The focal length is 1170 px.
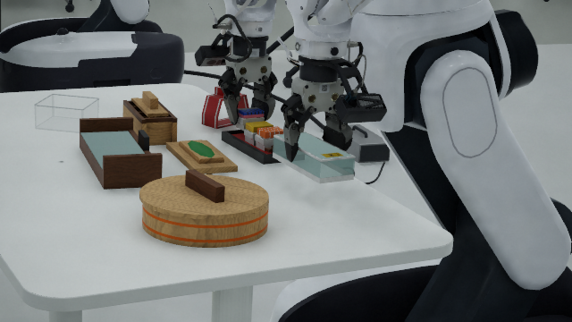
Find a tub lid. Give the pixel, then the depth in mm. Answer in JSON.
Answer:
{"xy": [236, 196], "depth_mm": 1590}

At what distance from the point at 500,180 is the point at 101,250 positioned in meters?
0.79

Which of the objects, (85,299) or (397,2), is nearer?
(85,299)

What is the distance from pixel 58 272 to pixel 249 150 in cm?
58.0

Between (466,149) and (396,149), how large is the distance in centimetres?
22.0

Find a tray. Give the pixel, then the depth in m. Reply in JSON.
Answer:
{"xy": [233, 137], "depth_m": 1.991}

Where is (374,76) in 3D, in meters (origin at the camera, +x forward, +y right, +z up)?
(1.922, 0.146, 0.139)

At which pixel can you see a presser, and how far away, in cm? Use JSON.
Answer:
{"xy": [150, 101], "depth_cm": 198.9}

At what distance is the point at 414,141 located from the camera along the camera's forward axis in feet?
7.09

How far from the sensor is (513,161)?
200.9cm

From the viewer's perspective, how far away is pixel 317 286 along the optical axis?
2.26m

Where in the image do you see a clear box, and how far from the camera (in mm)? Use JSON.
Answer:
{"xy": [67, 119], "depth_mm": 2014}

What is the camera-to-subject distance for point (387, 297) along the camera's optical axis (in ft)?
7.53

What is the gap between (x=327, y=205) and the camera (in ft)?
5.64

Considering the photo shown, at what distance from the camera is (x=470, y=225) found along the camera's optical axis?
2.21 m

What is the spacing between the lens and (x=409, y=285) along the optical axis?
231.8 cm

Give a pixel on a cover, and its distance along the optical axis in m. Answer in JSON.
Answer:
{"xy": [314, 165], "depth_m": 1.695}

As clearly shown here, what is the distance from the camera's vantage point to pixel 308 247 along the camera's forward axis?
1.55m

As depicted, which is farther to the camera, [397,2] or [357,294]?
[357,294]

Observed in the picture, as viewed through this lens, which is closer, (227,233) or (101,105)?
(227,233)

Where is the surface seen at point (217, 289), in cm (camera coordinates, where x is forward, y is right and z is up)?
(143.7, -8.4, -15.7)

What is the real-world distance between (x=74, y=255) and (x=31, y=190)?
0.27 meters
